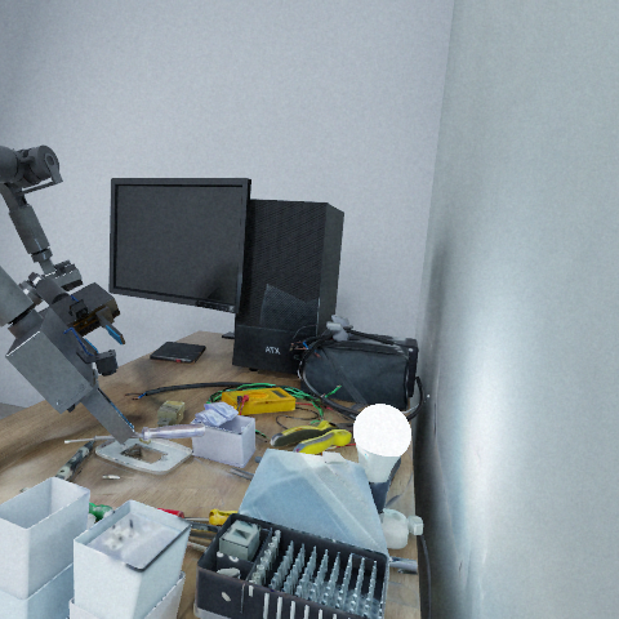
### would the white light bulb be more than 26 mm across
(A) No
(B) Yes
(B) Yes

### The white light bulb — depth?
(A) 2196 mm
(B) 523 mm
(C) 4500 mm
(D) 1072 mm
(B) 523 mm

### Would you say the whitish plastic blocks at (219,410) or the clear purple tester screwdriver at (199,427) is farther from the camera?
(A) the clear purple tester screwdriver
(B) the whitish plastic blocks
(B) the whitish plastic blocks

